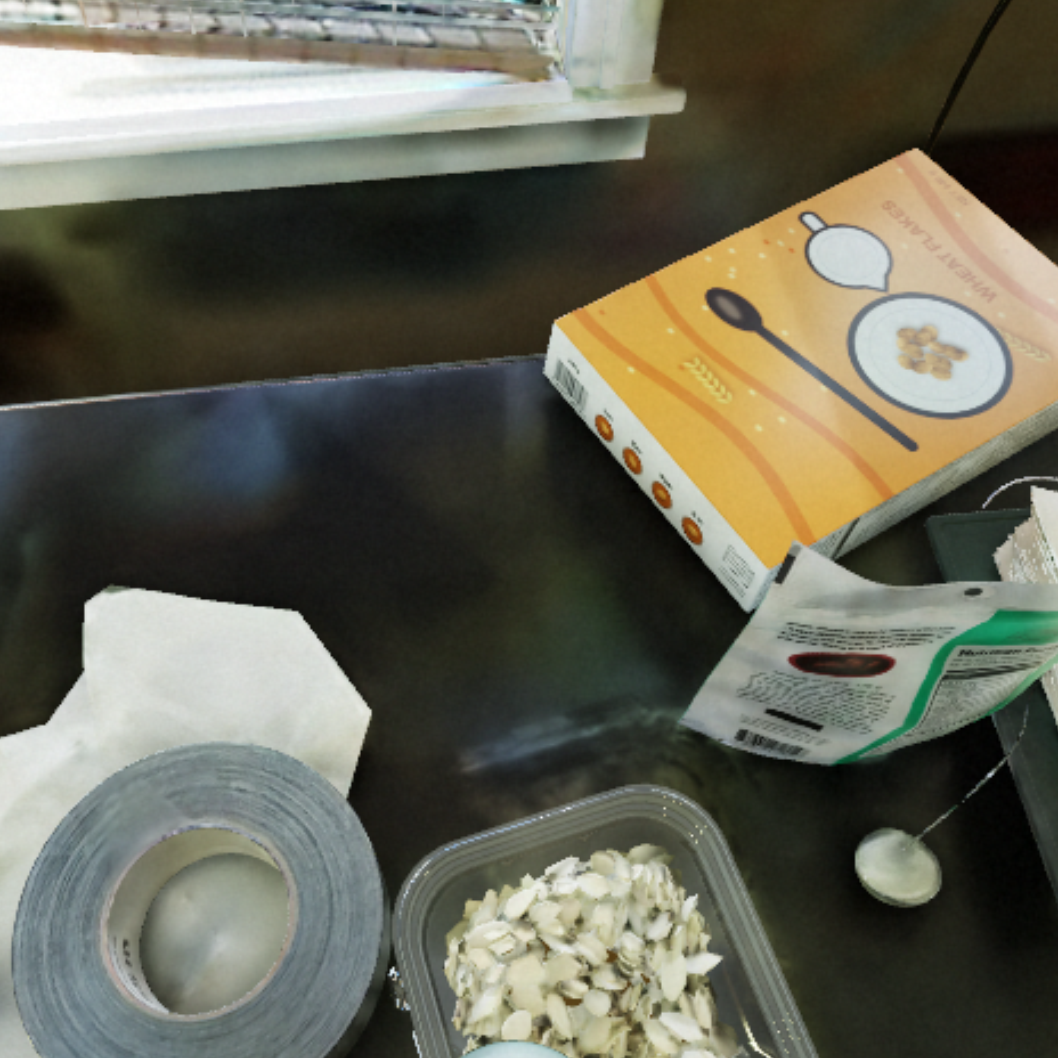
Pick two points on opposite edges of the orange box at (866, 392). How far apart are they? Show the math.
Real size ≈ 20.1 cm
Edges: (763, 219), (931, 501)
Size in pixels = sqrt((931 - 763)^2 + (501 - 219)^2) = 328 px
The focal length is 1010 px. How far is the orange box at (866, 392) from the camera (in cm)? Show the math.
Depth = focal length * real size / size in pixels = 1010 * 20.1 / 328 = 61.9 cm
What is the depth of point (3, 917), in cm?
47.0
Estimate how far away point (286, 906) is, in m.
0.474
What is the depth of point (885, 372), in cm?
56.9
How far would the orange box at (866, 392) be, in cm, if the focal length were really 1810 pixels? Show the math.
Depth = focal length * real size / size in pixels = 1810 * 20.1 / 328 = 110.9 cm
